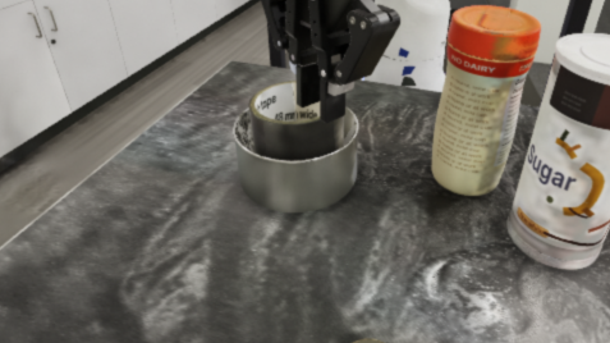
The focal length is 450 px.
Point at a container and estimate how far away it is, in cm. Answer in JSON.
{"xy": [494, 73], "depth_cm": 36.7}
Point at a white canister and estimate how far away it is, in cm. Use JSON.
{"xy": [592, 146], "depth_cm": 30.8}
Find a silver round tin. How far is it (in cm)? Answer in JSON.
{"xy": [294, 179], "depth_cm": 39.2}
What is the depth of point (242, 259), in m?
0.369
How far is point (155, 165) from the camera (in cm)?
47.0
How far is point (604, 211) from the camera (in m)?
0.336
